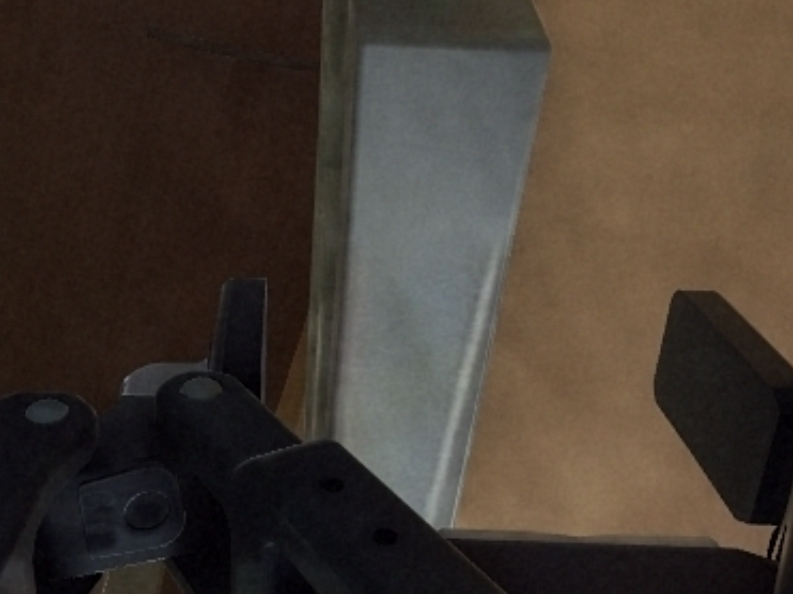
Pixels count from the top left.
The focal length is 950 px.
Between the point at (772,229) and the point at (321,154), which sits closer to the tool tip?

Looks like the point at (321,154).

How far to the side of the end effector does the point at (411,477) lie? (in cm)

Estimate: 0.4 cm to the left.

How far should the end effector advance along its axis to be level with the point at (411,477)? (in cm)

Around 1.4 cm to go.

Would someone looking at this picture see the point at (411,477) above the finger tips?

No.

